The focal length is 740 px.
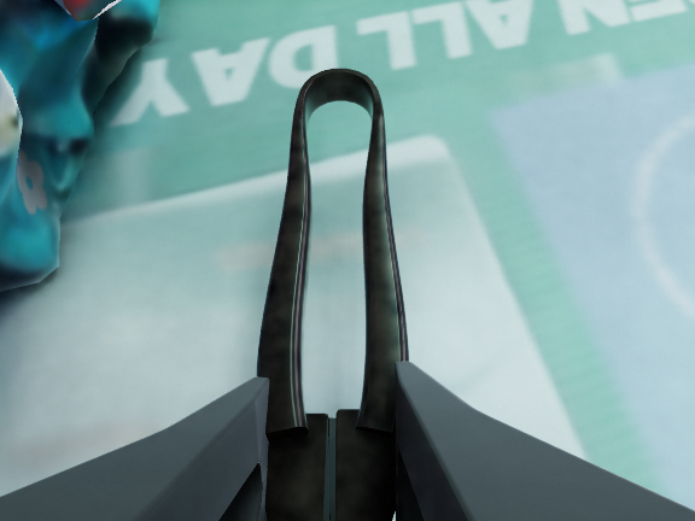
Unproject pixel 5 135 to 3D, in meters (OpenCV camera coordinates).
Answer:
(-0.058, -0.021, 0.128)

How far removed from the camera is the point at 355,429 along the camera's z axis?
0.368 feet

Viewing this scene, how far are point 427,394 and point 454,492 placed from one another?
33mm

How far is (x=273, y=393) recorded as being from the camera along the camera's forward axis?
0.11m

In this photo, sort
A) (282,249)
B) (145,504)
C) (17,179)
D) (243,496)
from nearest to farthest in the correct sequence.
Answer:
(145,504) → (243,496) → (282,249) → (17,179)

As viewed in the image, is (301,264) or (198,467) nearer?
(198,467)

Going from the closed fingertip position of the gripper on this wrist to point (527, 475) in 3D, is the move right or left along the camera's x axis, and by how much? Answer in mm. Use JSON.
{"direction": "right", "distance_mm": 17}

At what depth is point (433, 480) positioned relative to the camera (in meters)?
0.07

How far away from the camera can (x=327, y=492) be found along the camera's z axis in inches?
4.31

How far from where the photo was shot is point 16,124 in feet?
0.43

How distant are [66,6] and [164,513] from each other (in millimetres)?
110

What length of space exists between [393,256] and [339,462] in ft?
0.12

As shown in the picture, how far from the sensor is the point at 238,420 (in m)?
0.09

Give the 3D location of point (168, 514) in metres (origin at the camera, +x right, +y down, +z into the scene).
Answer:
(-0.015, 0.022, 0.064)

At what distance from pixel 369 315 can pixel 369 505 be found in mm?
29

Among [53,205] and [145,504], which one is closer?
[145,504]

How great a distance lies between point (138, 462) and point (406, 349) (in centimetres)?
5.4

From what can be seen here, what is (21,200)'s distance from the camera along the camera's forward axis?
159 mm

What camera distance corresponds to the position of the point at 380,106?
14.1 centimetres

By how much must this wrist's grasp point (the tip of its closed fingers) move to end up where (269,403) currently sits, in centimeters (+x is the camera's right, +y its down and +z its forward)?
(-0.9, -0.1, -0.6)

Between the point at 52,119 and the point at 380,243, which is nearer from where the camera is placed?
the point at 380,243

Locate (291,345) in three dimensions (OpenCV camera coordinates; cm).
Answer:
(-0.9, 1.3, 11.7)

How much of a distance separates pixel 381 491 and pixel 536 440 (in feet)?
0.14

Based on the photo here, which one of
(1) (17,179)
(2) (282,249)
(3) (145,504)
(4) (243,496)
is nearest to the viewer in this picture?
(3) (145,504)

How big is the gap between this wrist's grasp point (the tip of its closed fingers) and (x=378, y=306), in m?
0.02

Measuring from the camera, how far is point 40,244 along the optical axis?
0.16 metres

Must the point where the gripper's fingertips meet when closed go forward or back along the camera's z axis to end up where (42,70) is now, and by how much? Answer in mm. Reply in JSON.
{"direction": "forward", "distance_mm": 43}
